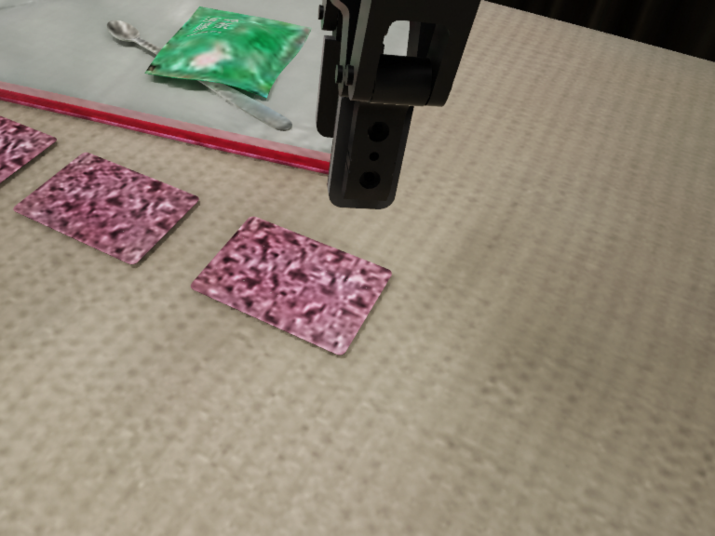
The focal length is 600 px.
- does the spot at pixel (651, 270) sit further than 80 centimetres away from the lens
- no
- Estimate how far from the lens the green packet @ (229, 40) is. Report lengths in cm. Roughly is fine. Write numbers in words.
- forty-two centimetres
- Which is closer to the camera if you compare the spoon @ (260, 112) and the spot at pixel (501, 378)?
- the spot at pixel (501, 378)
